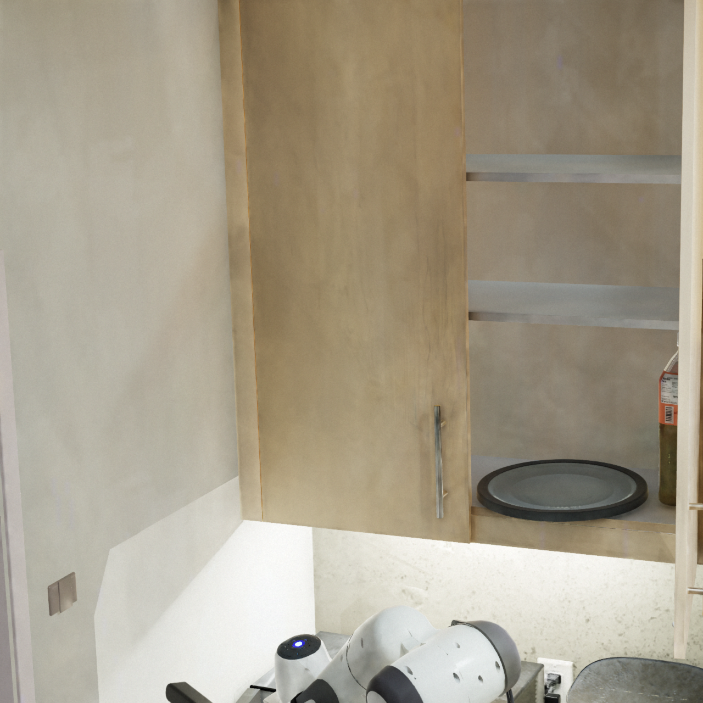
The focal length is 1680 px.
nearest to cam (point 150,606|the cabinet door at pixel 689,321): the cabinet door at pixel 689,321
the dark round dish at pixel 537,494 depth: 2.95 metres
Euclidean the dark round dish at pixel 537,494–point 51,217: 1.00 metres
